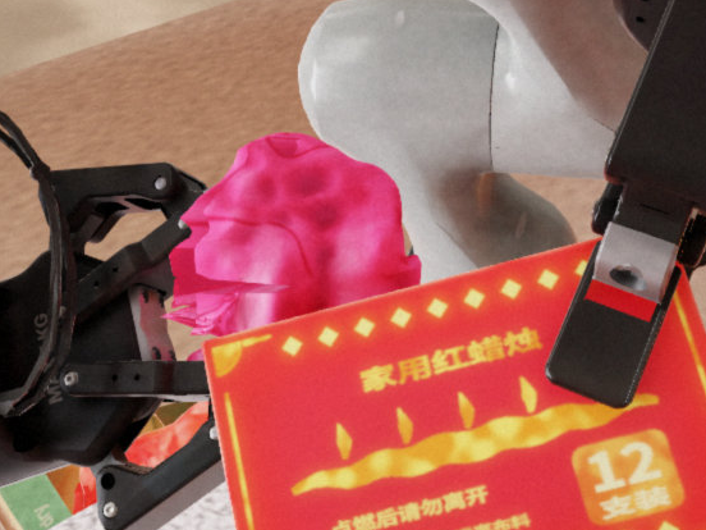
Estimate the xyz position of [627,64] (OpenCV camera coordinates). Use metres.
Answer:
(0.151, -0.110, 0.635)

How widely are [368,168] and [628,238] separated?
111 mm

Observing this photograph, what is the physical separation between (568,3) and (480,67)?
7.5 centimetres

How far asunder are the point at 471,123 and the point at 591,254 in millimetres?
400

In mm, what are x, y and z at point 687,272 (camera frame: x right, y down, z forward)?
(97, 2, 334)

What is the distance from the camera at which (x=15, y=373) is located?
0.423m

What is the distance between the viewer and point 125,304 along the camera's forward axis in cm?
41.7

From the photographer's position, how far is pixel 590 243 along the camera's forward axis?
0.284 m

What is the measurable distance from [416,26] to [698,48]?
0.430 m

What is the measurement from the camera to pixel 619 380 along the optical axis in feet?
0.885

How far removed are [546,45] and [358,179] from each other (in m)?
0.300

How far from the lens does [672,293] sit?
0.275 metres

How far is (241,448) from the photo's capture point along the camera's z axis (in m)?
0.281

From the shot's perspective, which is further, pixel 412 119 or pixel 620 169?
pixel 412 119

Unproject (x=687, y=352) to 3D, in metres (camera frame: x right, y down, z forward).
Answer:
(0.079, 0.021, 0.272)

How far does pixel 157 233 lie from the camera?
41.5 cm

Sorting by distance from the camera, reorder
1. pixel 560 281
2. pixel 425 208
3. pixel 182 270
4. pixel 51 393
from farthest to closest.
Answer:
pixel 425 208, pixel 51 393, pixel 182 270, pixel 560 281

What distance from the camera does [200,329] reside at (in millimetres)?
329

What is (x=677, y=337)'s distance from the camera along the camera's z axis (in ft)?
0.898

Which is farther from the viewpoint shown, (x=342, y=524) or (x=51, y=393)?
(x=51, y=393)

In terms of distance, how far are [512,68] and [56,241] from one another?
1.096ft

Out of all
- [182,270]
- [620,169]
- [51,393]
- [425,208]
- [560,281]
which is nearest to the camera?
[620,169]

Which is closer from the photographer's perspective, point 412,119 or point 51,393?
point 51,393
